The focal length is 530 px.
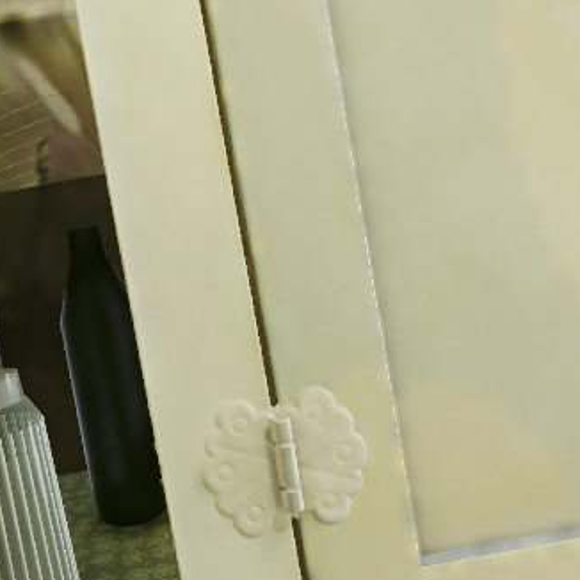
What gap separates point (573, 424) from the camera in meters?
0.241

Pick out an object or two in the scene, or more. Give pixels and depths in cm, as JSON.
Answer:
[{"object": "ribbed glass container", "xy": [16, 532], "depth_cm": 22.1}]

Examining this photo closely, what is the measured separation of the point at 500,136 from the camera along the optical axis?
231 mm

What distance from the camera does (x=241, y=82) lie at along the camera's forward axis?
19.3 cm

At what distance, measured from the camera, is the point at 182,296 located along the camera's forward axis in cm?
18.7

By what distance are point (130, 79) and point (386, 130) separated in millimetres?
97

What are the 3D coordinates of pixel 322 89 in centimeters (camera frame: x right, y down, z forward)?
(0.6, -7.1, 20.3)

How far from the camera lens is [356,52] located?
214 millimetres

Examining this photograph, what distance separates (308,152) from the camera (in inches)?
7.92

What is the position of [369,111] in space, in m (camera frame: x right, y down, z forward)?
(0.022, -0.066, 0.216)

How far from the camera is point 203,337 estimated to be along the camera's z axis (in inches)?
7.45

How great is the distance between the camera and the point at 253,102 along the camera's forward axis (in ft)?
0.639
